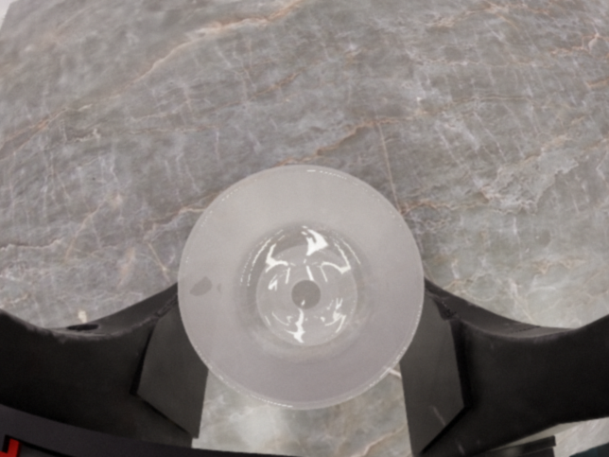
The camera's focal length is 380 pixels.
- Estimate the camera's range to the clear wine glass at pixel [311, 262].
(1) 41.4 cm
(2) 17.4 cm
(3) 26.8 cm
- 2
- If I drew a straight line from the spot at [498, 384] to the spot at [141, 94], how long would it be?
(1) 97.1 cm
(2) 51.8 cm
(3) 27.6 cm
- 3
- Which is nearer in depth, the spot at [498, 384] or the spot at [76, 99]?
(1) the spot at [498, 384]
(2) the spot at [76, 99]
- 1
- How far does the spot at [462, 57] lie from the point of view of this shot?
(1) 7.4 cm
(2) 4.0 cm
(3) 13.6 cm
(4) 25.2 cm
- 4
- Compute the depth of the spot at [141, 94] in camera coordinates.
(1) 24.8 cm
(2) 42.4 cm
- 1
